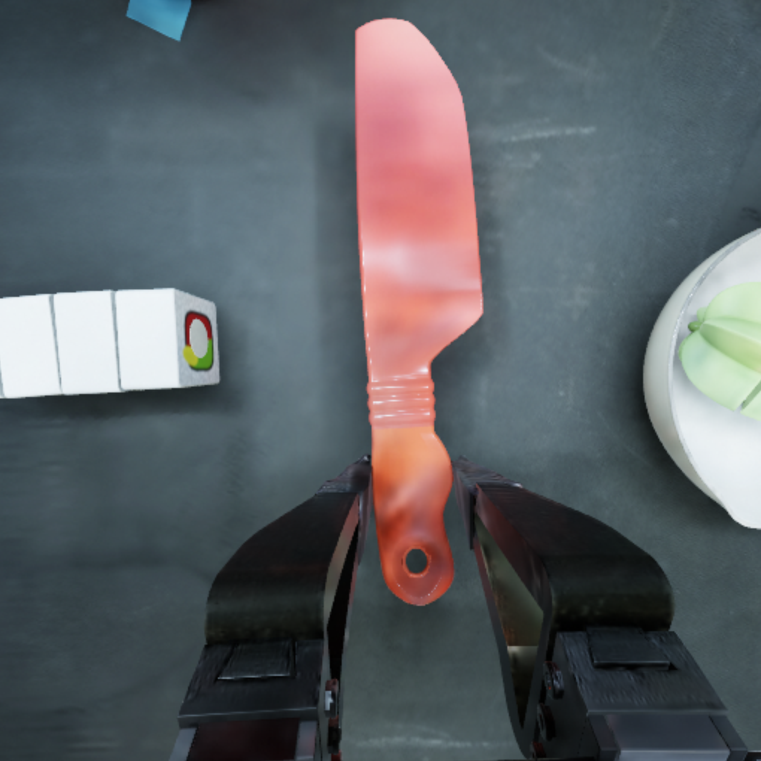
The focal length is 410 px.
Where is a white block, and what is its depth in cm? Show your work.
Location: (27, 369)
Edges: (22, 297), (32, 396)
Apparent size = √((32 - 22)² + (396 - 297)²) = 100 px
Actual size ≈ 3.7 cm
Depth = focal length × actual size / apparent size = 410 × 3.7 / 100 = 15.2 cm
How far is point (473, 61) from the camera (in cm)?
17.9
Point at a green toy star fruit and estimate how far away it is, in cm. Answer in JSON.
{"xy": [749, 351], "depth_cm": 14.7}
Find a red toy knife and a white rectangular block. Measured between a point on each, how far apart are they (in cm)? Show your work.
Red toy knife: at (434, 191), depth ≈ 13.8 cm
White rectangular block: at (182, 348), depth ≈ 15.4 cm
Offset across the image ≈ 10.7 cm
Depth offset = 15.4 - 13.8 = 1.6 cm
Total distance = √(offset across the image² + depth offset²) = √(10.7² + 1.6²) = 10.8 cm
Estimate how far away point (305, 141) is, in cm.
18.1
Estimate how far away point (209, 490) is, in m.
0.190
